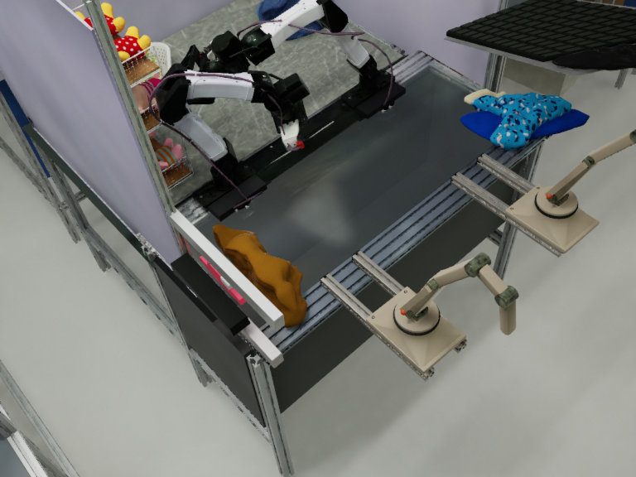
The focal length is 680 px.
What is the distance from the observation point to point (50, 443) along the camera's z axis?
233.3 centimetres

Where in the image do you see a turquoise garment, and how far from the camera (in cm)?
(551, 107), 213.0 cm

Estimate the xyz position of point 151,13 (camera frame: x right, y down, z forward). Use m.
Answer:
(-0.598, -0.810, 2.443)

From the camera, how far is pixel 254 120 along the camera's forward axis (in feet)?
7.387

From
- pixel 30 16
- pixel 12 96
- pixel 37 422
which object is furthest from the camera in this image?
pixel 12 96

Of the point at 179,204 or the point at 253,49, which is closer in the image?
the point at 253,49

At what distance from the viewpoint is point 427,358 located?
1.618 meters

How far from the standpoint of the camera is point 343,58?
7.957 feet

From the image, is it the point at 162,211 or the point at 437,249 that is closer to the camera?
the point at 162,211

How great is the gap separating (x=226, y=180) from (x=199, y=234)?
52.4 centimetres

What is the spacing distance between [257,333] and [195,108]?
3.302 feet

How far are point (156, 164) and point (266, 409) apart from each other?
0.865m

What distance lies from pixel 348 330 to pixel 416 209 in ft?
1.474

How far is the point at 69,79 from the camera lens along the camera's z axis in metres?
1.519

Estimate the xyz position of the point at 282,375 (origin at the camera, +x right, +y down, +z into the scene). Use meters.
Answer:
(-0.104, 0.406, 2.007)

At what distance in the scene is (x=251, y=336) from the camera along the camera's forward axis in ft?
5.214

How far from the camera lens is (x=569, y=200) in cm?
181.2

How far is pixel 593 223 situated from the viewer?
1.843 metres
